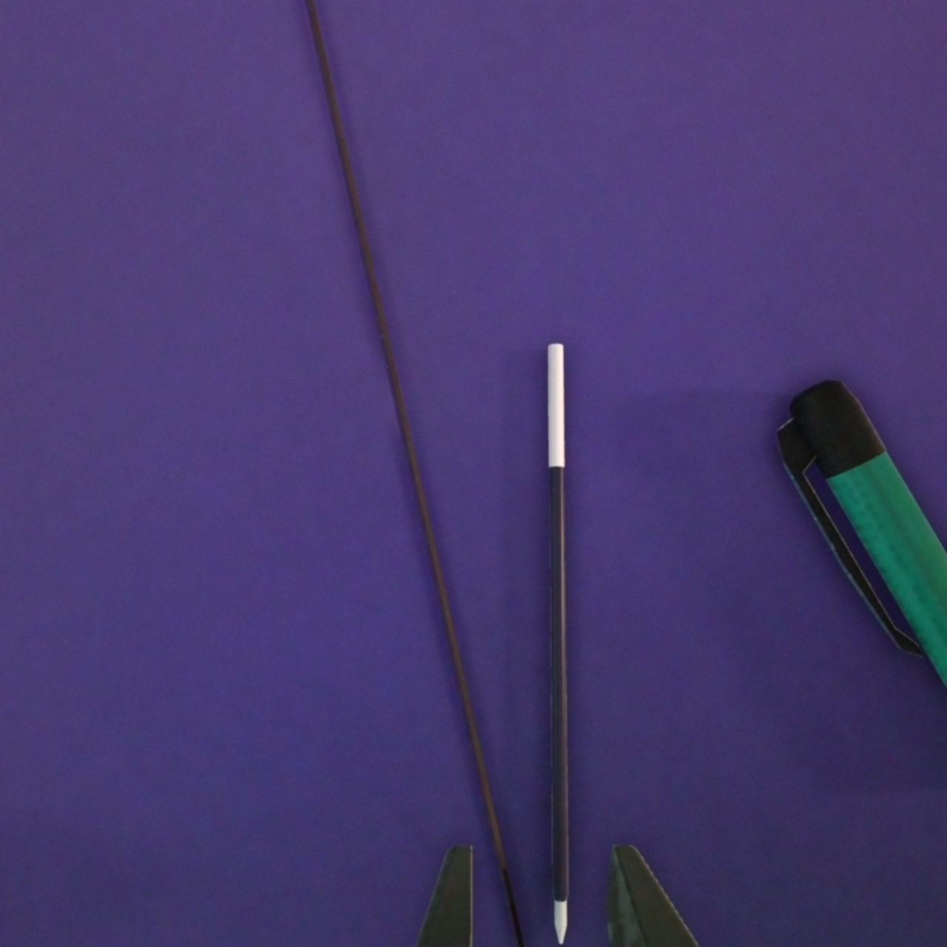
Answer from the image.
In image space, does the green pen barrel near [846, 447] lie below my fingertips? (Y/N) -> N
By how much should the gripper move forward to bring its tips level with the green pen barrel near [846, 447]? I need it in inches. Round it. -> ~2in
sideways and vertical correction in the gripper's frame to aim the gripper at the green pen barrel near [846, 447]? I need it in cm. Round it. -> Right 6cm; up 5cm
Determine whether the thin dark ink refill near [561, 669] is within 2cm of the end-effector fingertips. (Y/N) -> N
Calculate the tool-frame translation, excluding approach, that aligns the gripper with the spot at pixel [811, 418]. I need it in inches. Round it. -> Right 2in; up 2in
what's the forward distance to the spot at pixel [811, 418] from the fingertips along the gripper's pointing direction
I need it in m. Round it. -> ~0.05m
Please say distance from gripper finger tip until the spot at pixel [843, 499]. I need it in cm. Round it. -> ~8cm
